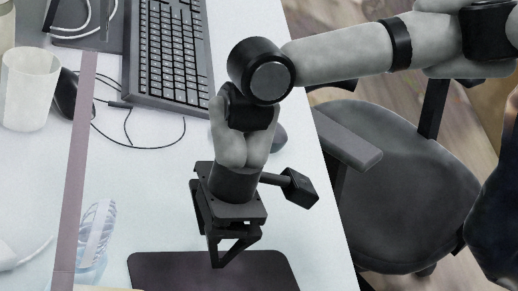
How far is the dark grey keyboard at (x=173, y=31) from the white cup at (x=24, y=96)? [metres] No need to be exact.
0.4
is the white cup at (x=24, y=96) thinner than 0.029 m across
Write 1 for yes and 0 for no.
0
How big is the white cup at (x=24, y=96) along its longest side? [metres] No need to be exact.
0.1
